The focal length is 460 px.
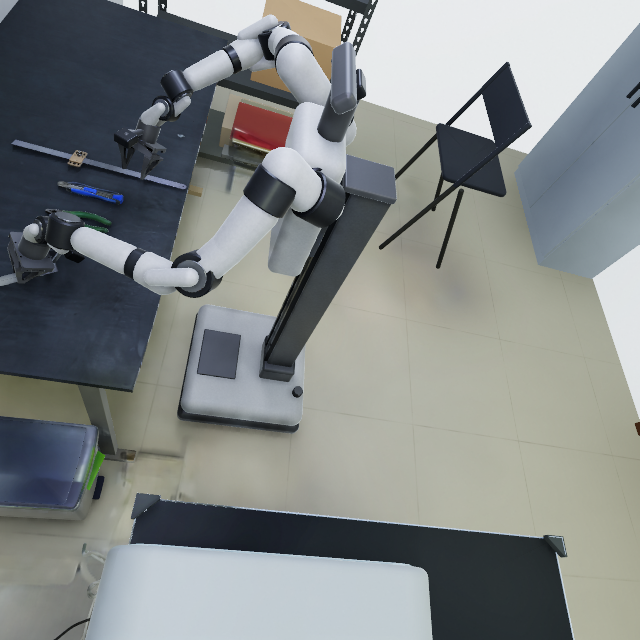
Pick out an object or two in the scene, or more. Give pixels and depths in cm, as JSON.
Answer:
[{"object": "blue utility knife", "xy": [94, 193], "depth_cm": 129.2}]

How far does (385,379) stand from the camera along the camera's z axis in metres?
2.26

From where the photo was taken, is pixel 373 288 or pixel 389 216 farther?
pixel 389 216

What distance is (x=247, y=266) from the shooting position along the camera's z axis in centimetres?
235.1

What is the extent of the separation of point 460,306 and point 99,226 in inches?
78.73

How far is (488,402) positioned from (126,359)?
1.88 metres

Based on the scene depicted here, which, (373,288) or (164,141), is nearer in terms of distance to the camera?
(164,141)

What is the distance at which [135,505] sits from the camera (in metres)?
0.82

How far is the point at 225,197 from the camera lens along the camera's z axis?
253.7cm

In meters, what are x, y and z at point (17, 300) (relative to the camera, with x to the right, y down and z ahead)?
(-0.716, -0.046, 1.093)

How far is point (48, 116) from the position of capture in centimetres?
139.6

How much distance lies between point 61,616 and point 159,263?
129.0cm

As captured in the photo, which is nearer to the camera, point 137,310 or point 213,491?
point 137,310

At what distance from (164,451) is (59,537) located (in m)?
0.43

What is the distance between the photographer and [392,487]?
200.1 cm

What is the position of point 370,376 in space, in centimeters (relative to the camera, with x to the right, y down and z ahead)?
(24.6, 27.5, 224.7)

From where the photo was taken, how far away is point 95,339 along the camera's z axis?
3.619ft

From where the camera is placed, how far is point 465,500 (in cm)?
207.4
